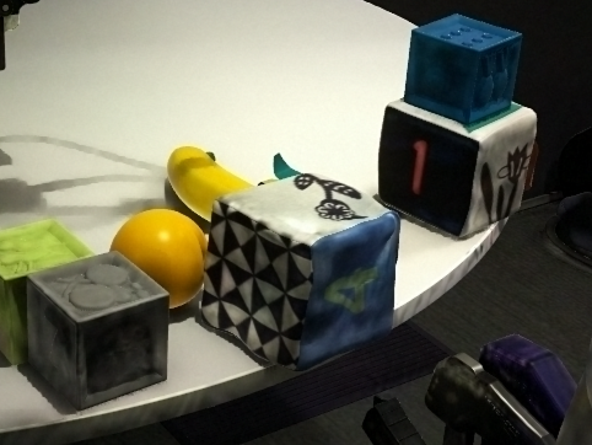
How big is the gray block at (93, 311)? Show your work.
True size: about 7.6 cm
Edge pixels: (79, 259), (118, 396)
Size in the image = sqrt((118 - 79)^2 + (396 - 259)^2) = 142 px
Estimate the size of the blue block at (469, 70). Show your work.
True size: about 7.7 cm
Edge pixels: (407, 60), (515, 78)
Size in the image = sqrt((515 - 407)^2 + (78 - 60)^2) = 109 px
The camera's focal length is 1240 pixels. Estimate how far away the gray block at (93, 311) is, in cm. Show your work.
Depth = focal length * true size / size in the image = 1240 * 7.6 / 142 = 66.4 cm
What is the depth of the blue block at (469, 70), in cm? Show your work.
Depth = focal length * true size / size in the image = 1240 * 7.7 / 109 = 87.6 cm
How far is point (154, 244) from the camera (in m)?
0.698
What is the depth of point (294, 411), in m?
1.901
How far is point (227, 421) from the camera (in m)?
1.864
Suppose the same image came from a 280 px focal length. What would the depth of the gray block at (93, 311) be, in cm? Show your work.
Depth = focal length * true size / size in the image = 280 * 7.6 / 142 = 15.0 cm
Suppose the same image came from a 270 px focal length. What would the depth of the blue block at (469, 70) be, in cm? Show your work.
Depth = focal length * true size / size in the image = 270 * 7.7 / 109 = 19.1 cm
